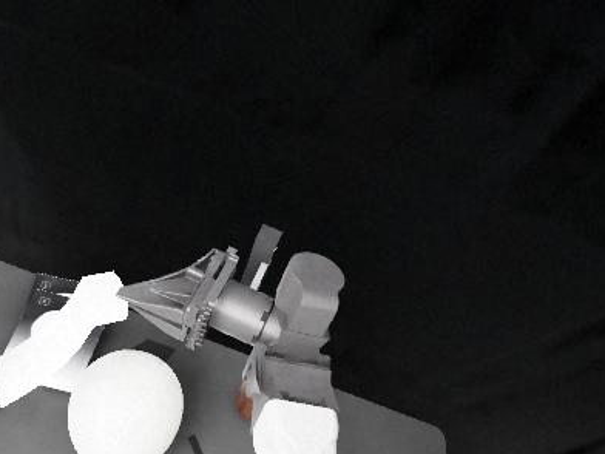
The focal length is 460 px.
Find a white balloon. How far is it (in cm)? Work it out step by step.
Position in the image: (141, 391)
Endpoints: (78, 378), (171, 441)
Size in pixels = √((171 - 78)² + (441 - 378)²) = 112 px
Real size ≈ 15.9 cm
Depth = focal length × real size / size in pixels = 460 × 15.9 / 112 = 65.3 cm
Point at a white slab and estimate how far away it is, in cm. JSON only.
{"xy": [77, 311], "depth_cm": 49.0}
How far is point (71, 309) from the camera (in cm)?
50.4
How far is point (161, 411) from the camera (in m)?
0.628
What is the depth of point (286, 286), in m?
0.442
